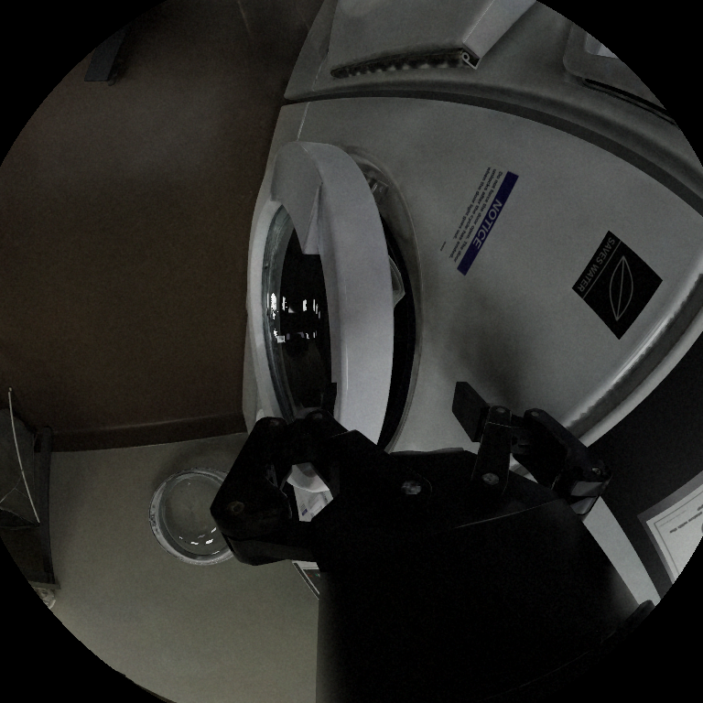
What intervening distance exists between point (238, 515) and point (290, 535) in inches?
0.64

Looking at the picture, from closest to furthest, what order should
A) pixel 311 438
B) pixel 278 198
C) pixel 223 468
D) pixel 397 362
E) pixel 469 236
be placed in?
pixel 311 438
pixel 469 236
pixel 278 198
pixel 397 362
pixel 223 468

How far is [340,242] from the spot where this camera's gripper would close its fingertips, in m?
0.103

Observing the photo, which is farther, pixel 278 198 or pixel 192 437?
pixel 192 437

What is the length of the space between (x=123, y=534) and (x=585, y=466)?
63.24 inches

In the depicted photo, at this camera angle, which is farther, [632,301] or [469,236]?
[469,236]

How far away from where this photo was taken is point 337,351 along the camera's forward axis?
194mm

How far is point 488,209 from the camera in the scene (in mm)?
135

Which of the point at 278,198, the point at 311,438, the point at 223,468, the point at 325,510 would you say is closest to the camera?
the point at 325,510

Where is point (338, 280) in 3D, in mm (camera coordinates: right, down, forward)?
(-9, -46, 175)

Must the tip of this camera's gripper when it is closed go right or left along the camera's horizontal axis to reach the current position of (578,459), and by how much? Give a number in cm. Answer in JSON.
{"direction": "right", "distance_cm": 6.0}

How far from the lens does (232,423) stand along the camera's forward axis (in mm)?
1442

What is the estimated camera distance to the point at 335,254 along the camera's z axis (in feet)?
0.569

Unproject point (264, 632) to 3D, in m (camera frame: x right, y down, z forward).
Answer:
(-0.385, 1.247, 0.710)

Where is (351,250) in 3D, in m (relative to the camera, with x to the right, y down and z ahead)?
(0.000, -0.067, 0.174)

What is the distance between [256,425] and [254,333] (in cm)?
50.6

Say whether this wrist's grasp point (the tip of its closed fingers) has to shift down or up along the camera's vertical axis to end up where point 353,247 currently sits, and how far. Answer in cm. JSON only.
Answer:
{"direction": "up", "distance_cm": 9.4}

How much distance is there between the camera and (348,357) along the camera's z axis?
0.601 ft

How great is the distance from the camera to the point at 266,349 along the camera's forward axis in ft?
1.912

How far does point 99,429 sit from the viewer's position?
1.047 m

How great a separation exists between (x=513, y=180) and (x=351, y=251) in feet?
0.371

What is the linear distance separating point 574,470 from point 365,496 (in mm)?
80

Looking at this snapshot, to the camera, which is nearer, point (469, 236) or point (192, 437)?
point (469, 236)

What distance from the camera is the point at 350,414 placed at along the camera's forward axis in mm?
201

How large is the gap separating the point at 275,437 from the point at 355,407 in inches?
4.19

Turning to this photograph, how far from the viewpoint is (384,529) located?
62mm

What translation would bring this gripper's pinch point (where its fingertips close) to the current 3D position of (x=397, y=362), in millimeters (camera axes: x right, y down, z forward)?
(124, 13, 717)
